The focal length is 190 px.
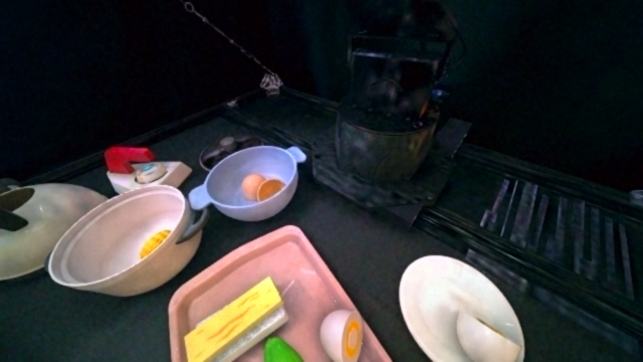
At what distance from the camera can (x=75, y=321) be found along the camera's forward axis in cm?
19.6

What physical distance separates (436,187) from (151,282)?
335 millimetres

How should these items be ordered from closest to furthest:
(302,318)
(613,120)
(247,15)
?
1. (302,318)
2. (613,120)
3. (247,15)

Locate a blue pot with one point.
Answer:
(245, 162)

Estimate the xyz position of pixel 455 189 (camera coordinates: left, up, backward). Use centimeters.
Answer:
(-20.2, -1.3, -29.2)

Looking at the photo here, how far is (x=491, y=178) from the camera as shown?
11.96 inches

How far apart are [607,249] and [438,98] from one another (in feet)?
0.882

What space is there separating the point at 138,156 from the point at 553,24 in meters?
0.566

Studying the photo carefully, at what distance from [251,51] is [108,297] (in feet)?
1.847

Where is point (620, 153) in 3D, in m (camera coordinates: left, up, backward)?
(-0.397, 0.037, -0.258)

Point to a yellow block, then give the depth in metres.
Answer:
[218,325], 0.157 metres

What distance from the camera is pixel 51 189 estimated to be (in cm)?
24.2

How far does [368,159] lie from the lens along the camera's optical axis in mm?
237

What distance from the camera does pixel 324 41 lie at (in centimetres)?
42.8

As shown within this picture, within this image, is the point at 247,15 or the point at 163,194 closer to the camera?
the point at 163,194

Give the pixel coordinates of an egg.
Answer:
[492,345]

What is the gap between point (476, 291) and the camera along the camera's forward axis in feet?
0.632

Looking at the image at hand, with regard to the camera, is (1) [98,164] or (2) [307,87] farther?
(2) [307,87]

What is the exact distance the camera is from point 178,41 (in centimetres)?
39.9

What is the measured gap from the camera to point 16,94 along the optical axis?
0.951 feet
